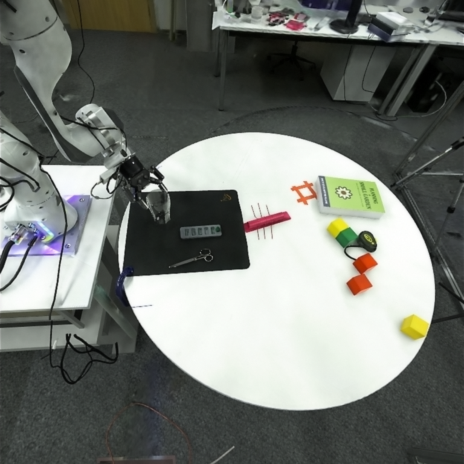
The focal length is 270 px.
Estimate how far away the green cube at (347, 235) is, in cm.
102.0
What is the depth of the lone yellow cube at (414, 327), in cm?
86.1
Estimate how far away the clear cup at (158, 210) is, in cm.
100.9
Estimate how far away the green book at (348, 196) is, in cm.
111.4
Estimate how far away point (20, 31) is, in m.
0.498
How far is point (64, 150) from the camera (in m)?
0.702
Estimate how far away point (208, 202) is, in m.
1.089
